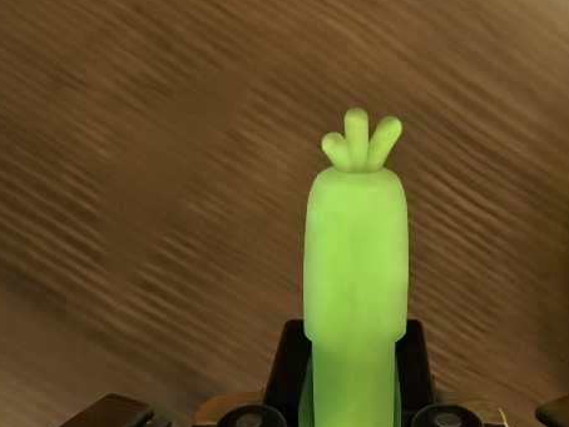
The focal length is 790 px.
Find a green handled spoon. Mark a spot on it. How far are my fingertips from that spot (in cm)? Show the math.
Where the fingertips would meet: at (353, 357), depth ≈ 17.6 cm
Green handled spoon: at (361, 210), depth ≈ 14.8 cm
Forward = object depth − fingertip depth = 14.8 − 17.6 = -2.8 cm
Right of the fingertips ≈ 0.2 cm
Down from the fingertips ≈ -3.2 cm
Straight-line distance = √(forward² + right² + down²) = √((-2.8)² + 0.2² + (-3.2)²) = 4.3 cm
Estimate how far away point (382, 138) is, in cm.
14.9
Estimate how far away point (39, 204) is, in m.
0.224
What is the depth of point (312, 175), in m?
0.222
